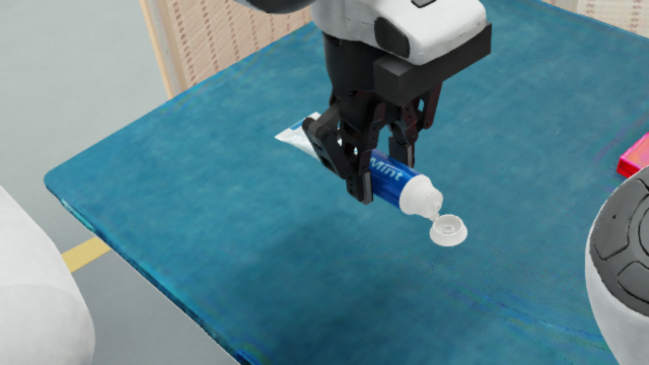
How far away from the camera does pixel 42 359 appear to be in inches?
13.36

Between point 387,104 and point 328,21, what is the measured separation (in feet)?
0.341

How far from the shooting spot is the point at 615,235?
0.310 metres

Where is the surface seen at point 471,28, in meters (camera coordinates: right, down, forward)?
(0.098, -0.103, 0.553)

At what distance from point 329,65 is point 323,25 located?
1.68 inches

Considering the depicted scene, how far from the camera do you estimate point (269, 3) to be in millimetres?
484

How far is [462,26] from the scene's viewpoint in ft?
1.792

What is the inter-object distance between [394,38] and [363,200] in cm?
19.4

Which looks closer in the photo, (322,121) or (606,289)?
(606,289)

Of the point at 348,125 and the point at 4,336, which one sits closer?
the point at 4,336

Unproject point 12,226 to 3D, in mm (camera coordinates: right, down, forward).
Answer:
(-138, 19, 366)

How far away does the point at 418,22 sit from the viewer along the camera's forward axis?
0.540 metres

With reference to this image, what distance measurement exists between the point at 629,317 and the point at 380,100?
374 mm

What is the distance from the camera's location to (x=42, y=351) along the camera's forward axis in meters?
0.339

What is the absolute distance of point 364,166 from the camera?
67.3cm

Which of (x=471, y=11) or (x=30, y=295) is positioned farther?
(x=471, y=11)

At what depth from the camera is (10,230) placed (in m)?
0.362
